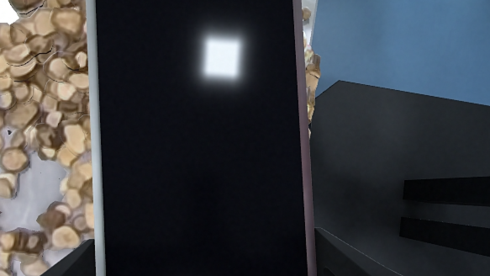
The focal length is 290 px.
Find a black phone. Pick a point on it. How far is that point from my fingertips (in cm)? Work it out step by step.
Where the fingertips would meet: at (207, 245), depth ≈ 11.0 cm
Black phone: at (207, 246), depth ≈ 10.3 cm
Forward = object depth - fingertip depth = 10.3 - 11.0 = -0.7 cm
Right of the fingertips ≈ 0.0 cm
Down from the fingertips ≈ -0.1 cm
Distance = √(forward² + right² + down²) = √((-0.7)² + 0.0² + (-0.1)²) = 0.7 cm
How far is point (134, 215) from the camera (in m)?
0.10
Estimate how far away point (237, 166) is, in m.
0.10
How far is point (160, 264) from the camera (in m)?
0.10
